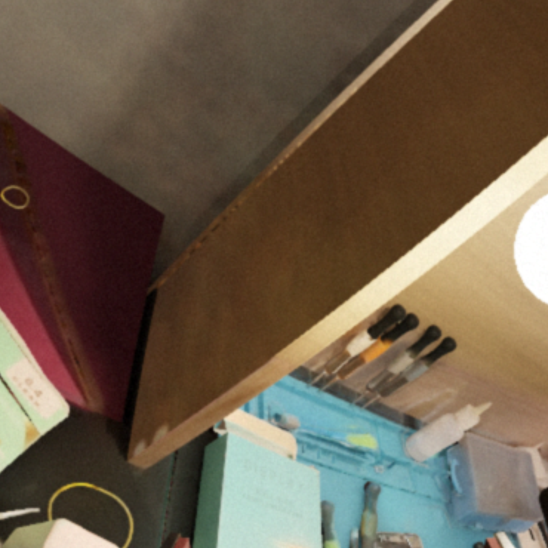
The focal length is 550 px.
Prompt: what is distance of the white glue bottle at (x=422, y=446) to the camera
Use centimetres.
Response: That's 61.2cm.

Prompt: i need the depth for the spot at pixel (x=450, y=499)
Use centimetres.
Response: About 62.2cm.

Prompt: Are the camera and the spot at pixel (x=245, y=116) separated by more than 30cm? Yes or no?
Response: yes

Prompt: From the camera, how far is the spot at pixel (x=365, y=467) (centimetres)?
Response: It's roughly 55.6cm from the lens.

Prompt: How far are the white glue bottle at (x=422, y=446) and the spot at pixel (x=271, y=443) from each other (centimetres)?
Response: Roughly 22.1cm in a straight line.

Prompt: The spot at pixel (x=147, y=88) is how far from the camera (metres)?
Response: Roughly 0.518m.

